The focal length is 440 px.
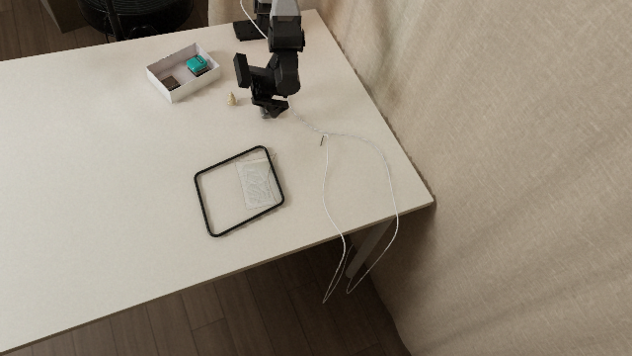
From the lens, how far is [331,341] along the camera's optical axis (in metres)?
1.665

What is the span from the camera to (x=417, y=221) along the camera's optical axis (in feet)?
4.295

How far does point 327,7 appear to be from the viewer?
1.427m

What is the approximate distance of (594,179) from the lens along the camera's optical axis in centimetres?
73.3

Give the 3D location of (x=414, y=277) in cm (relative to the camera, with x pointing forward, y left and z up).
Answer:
(143.4, -32.2, -32.5)

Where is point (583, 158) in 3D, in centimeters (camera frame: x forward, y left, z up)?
(74.5, -45.5, 3.3)

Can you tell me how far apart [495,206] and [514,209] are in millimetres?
54

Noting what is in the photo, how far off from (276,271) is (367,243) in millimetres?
461

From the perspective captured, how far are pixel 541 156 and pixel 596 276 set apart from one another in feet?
0.770

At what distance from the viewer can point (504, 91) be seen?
33.79 inches

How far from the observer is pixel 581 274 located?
0.821 metres

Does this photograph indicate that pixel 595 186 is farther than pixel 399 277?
No

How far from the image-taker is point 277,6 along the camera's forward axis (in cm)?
96.4

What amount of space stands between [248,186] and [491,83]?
2.001ft

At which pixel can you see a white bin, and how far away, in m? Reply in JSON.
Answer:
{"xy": [166, 68], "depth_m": 1.257}

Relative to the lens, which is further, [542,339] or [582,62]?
[542,339]

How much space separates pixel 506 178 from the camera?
917mm

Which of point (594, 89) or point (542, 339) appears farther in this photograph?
point (542, 339)
